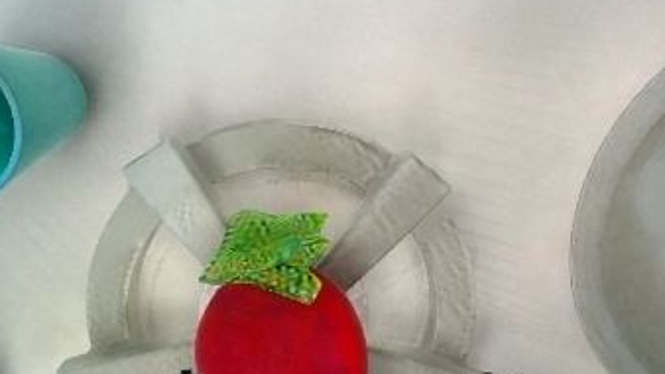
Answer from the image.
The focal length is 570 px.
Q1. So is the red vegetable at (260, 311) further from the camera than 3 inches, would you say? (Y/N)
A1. Y

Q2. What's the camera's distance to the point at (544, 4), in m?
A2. about 0.181 metres

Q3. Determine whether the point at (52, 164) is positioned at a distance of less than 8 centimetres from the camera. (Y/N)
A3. N

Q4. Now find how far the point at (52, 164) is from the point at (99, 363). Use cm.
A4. about 6.5 centimetres

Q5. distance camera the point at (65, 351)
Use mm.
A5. about 204 millimetres

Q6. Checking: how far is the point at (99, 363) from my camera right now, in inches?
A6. about 7.0 inches

